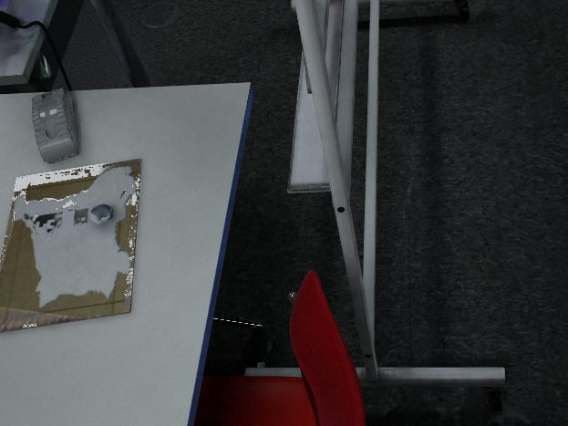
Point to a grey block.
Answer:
[52, 118]

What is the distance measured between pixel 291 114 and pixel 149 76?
509 millimetres

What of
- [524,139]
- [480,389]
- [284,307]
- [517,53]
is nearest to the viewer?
[480,389]

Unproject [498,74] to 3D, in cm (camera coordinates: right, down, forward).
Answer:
(61.6, -39.9, 234.9)

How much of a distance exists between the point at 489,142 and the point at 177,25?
3.716 feet

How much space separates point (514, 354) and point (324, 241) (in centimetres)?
55.0

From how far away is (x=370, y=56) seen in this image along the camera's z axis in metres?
2.17

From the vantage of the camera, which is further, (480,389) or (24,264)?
(480,389)

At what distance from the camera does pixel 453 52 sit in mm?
2435

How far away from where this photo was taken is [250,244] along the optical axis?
6.949 feet

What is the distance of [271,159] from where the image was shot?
2290 mm

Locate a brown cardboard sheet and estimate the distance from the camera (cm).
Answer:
(50, 274), 121.6 cm

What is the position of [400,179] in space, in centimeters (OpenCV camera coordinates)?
(30.9, -8.9, 216.9)

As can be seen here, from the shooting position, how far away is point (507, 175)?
211.8 centimetres

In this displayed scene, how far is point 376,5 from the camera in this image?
2.30 m

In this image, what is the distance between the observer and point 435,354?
1841 millimetres

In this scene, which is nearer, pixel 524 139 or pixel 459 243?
pixel 459 243

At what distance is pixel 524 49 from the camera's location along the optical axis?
2.39 meters

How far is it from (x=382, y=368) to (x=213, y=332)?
1.487ft

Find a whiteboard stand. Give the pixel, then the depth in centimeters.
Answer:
(315,166), 135.3 centimeters
